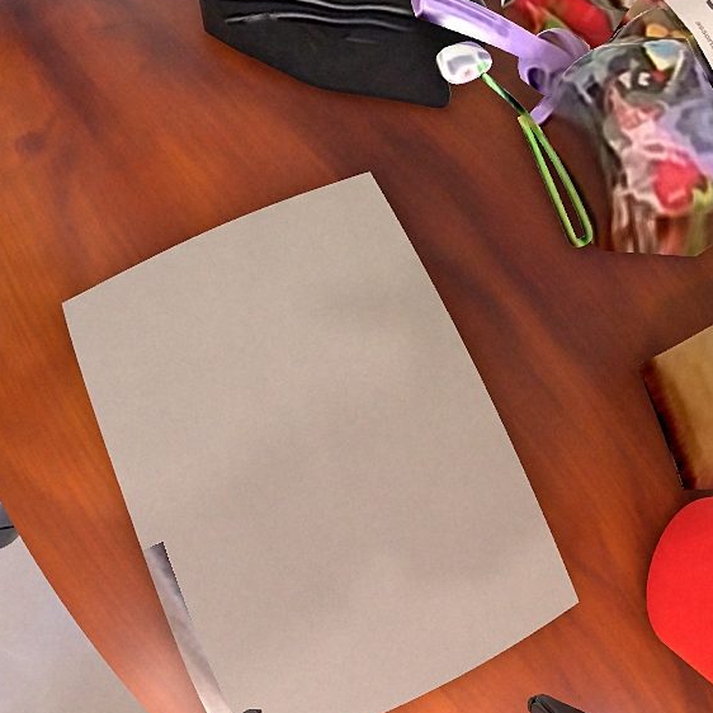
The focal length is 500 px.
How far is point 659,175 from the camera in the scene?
21.2 cm

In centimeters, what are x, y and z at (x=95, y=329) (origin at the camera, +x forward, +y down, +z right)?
(20.6, -1.3, -11.8)

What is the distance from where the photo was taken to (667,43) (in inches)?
7.64

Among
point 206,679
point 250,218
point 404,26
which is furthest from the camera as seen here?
point 404,26

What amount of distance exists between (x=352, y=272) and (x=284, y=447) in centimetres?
8.4

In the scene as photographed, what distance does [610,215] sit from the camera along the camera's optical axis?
0.795ft

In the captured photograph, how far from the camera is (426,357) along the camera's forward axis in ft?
0.717

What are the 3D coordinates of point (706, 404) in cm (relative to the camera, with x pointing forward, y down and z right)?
(20.6, 2.3, 17.4)

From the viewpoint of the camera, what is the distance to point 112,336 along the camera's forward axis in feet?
0.675

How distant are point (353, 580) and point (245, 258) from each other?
14.8cm

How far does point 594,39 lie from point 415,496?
32.9cm

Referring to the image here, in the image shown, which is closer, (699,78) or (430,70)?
(699,78)

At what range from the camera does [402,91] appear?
272 millimetres

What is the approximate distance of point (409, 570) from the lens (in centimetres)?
19.4

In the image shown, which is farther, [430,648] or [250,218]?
[250,218]

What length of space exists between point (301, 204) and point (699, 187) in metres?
0.209

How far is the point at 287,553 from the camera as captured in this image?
19.0 cm
